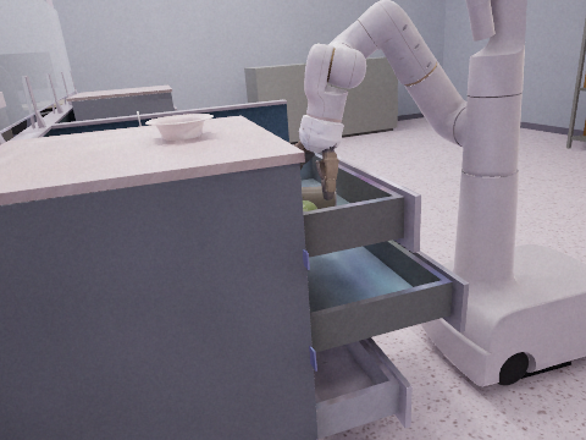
What's the distance to the white bowl seen at (182, 126) from the camera position, in inches? Answer in JSON.
Answer: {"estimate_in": 38.6}
What's the distance to the spot at (366, 25) from the camera position, in inches? Answer in JSON.
Answer: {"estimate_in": 46.7}
What's the distance to the spot at (568, 427) from the camera position, in inches? Answer in JSON.
Answer: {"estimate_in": 48.5}
What's the distance to the spot at (242, 168) from the camera position, in inches? Answer in JSON.
Answer: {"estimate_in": 30.3}
What's the distance to the spot at (65, 125) from the camera position, in inches? Answer in JSON.
Answer: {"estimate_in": 82.5}
What's the distance to the spot at (475, 378) from the camera position, in inches? Answer in JSON.
Answer: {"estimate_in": 53.2}
Tell which is farther away: the spot at (227, 439) or the spot at (36, 370). Answer in JSON.
Answer: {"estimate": "spot at (227, 439)"}
